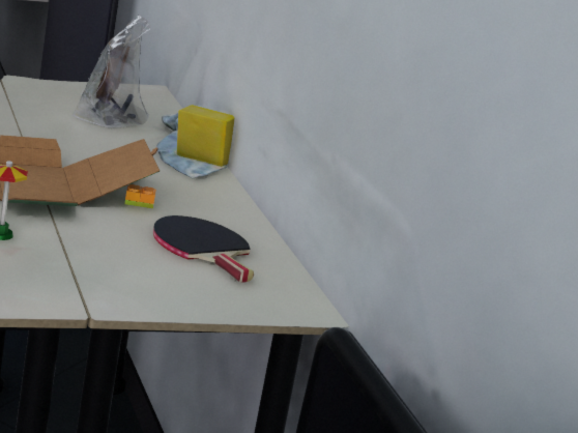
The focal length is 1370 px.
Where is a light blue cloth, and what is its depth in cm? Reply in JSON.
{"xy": [172, 120], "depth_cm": 296.1}
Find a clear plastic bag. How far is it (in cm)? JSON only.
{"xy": [113, 90], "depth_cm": 290.0}
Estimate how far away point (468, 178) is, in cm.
186.1
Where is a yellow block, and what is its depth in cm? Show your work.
Position in the image: (214, 144)
Endpoints: (178, 128), (231, 141)
Span in the image = sqrt((231 - 178)^2 + (141 - 128)^2) = 55 px
Actual span ≈ 11.3 cm
Depth = focal length * actual span / span in the image = 1370 * 11.3 / 55 = 281.5 cm
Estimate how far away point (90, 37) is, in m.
4.051
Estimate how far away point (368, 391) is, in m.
1.866
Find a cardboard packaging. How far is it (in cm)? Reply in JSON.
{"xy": [26, 153], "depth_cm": 267.3}
